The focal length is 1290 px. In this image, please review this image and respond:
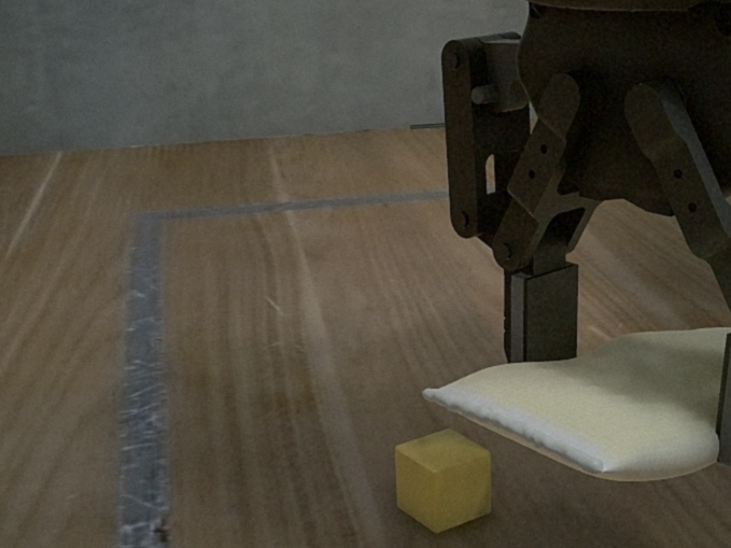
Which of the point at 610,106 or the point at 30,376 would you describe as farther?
the point at 30,376

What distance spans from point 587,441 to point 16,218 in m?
0.64

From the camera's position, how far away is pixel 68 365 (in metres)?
0.62

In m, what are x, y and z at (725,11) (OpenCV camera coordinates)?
(0.086, -0.063, 0.307)

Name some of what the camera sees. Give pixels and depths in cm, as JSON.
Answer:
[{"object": "yellow block", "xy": [424, 487], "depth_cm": 45.5}]

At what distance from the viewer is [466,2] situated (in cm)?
108.3

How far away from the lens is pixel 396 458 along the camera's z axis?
46.7cm

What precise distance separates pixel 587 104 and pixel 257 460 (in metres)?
0.24

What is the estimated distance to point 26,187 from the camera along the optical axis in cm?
95.7

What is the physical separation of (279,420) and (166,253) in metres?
0.26

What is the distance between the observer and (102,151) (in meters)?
1.06

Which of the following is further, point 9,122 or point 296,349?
point 9,122

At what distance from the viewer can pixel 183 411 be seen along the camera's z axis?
1.851ft

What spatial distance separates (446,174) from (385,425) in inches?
16.76

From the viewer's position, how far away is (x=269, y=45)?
107.4 centimetres

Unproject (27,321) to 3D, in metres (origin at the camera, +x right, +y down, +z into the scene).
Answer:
(-0.177, 0.025, 0.682)

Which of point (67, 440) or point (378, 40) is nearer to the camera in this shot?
point (67, 440)

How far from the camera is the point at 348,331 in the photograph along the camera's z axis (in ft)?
2.13
